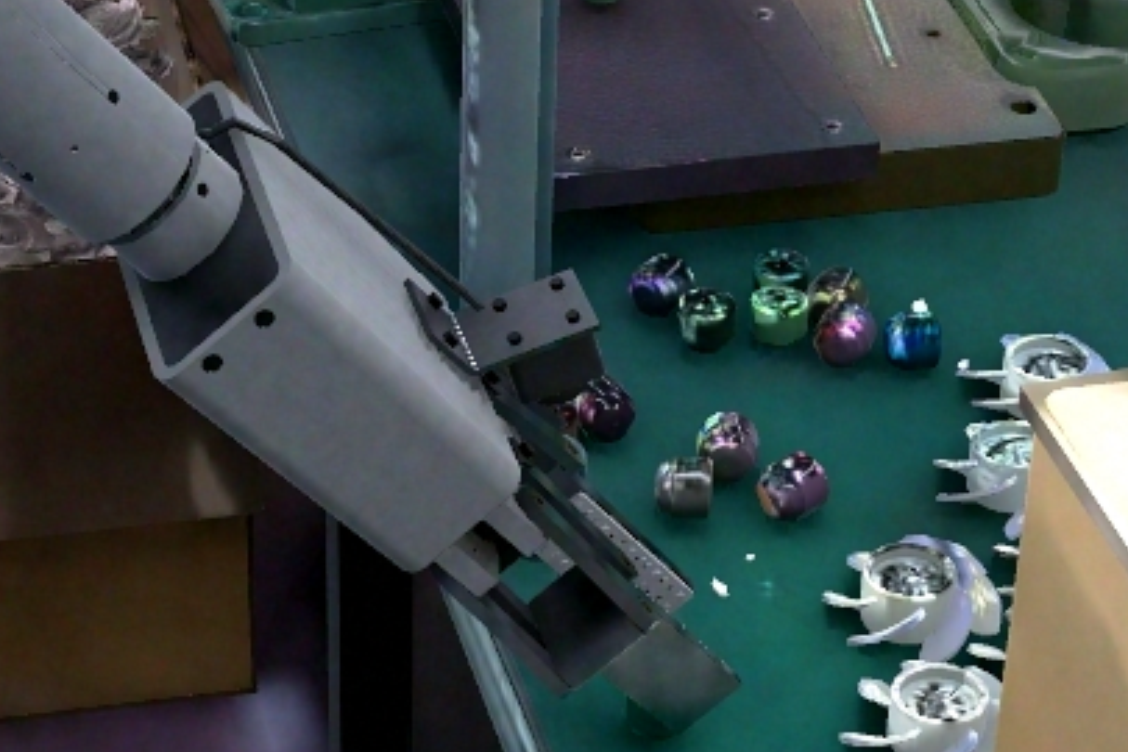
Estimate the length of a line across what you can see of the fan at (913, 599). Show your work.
Real span ≈ 4.0 cm
Endpoints: (866, 626), (980, 563)
Apparent span = √((980 - 866)² + (626 - 563)²) = 130 px
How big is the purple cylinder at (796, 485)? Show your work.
Real span ≈ 2.2 cm
Endpoints: (760, 503), (823, 472)
Apparent span = √((823 - 760)² + (503 - 472)²) = 70 px
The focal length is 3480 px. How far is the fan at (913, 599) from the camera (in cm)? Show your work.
Distance from the camera = focal length × real span / apparent span = 3480 × 4.0 / 130 = 107.1 cm
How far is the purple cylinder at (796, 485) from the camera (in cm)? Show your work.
Distance from the camera = focal length × real span / apparent span = 3480 × 2.2 / 70 = 109.4 cm
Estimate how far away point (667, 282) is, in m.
1.157
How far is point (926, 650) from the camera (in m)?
1.022
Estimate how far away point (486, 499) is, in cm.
87.1
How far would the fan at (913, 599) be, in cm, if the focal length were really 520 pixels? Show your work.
Distance from the camera = focal length × real span / apparent span = 520 × 4.0 / 130 = 16.0 cm
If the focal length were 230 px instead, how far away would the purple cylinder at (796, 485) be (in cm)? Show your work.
Distance from the camera = focal length × real span / apparent span = 230 × 2.2 / 70 = 7.2 cm
